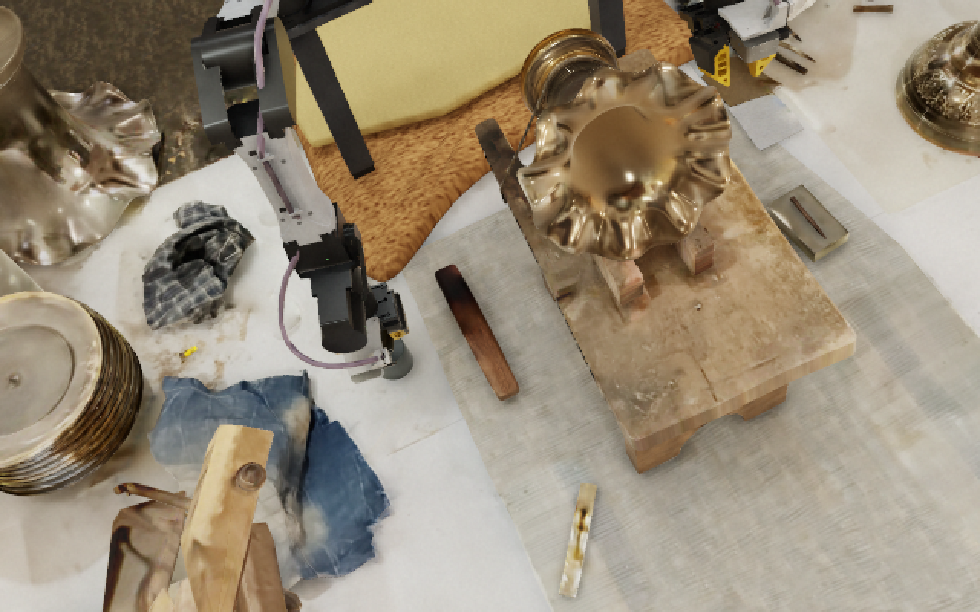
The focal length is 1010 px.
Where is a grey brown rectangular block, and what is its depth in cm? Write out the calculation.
Pixel: (833, 228)
Edge pixels: (782, 196), (832, 250)
Size in pixels = √((832 − 782)² + (250 − 196)²) = 74 px
True size ≈ 11.2 cm
Distance = focal length × true size / size in pixels = 1010 × 11.2 / 74 = 152.9 cm
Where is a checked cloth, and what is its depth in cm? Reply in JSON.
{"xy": [190, 288], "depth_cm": 162.3}
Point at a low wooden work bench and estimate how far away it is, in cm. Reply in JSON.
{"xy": [744, 319], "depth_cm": 113.3}
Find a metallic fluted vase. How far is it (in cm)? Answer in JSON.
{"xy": [628, 166], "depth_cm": 116.9}
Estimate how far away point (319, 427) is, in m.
1.47
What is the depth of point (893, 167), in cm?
153.6
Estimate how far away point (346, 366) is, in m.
1.25
